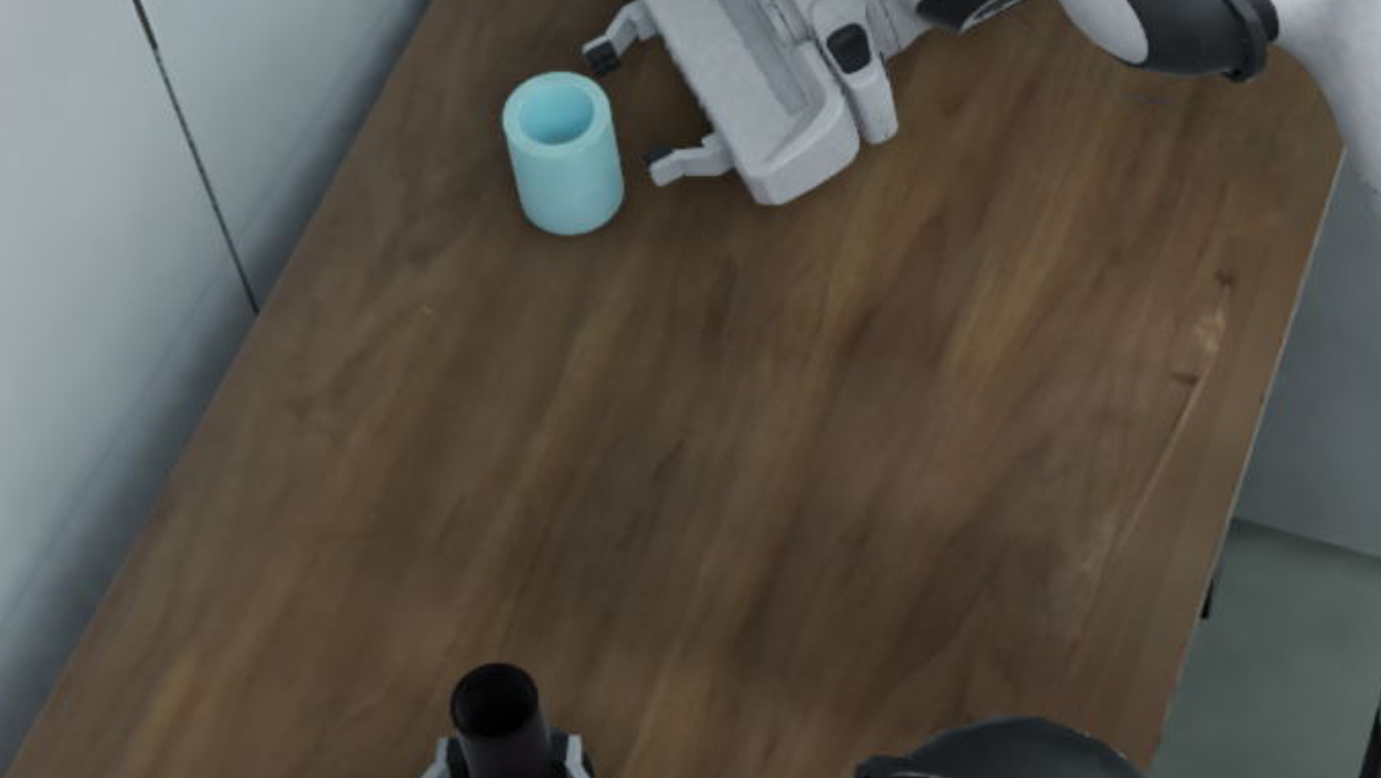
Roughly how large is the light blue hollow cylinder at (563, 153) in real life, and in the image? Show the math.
Actual size: about 10.0 cm
Endpoints: (548, 73), (579, 232)
Size in pixels = sqrt((579 - 548)^2 + (232 - 73)^2) = 162 px
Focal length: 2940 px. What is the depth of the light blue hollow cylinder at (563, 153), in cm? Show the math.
Distance = focal length * actual size / size in pixels = 2940 * 10.0 / 162 = 181.5 cm
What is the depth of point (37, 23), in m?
1.580
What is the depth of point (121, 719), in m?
1.612
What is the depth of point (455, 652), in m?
1.631
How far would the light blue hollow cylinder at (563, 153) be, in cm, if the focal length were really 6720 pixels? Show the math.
Distance = focal length * actual size / size in pixels = 6720 * 10.0 / 162 = 414.8 cm
